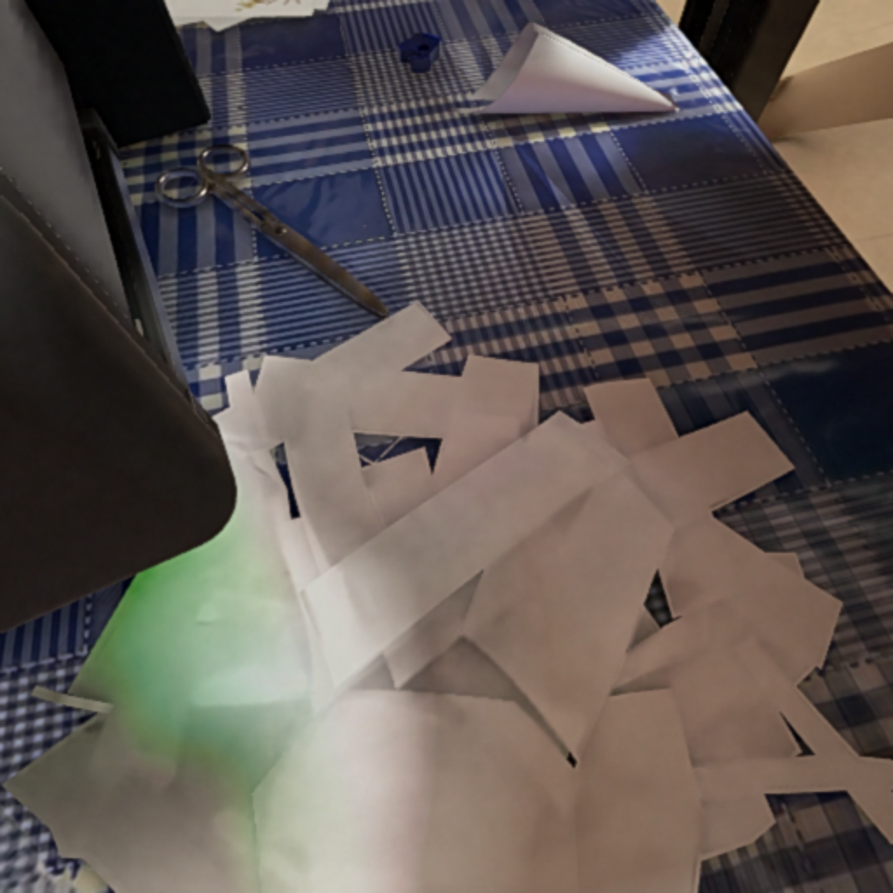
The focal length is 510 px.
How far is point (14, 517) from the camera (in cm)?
12.4
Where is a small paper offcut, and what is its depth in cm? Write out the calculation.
Location: (618, 846)
Endpoints: (573, 795), (697, 789)
Apparent size = √((697 - 573)² + (795 - 789)²) = 124 px
True size ≈ 4.1 cm
Distance = focal length · true size / apparent size = 510 · 4.1 / 124 = 16.9 cm
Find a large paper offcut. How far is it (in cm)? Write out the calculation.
Location: (403, 557)
Endpoints: (317, 639), (591, 431)
Apparent size = √((591 - 317)² + (639 - 431)²) = 344 px
True size ≈ 13.4 cm
Distance = focal length · true size / apparent size = 510 · 13.4 / 344 = 19.9 cm
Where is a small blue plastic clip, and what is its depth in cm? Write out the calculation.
Location: (415, 49)
Endpoints: (397, 53), (441, 53)
Apparent size = 441 - 397 = 44 px
True size ≈ 3.1 cm
Distance = focal length · true size / apparent size = 510 · 3.1 / 44 = 35.9 cm
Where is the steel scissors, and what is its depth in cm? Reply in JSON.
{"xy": [279, 236], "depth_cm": 28.1}
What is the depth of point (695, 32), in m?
0.602
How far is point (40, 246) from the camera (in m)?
0.106
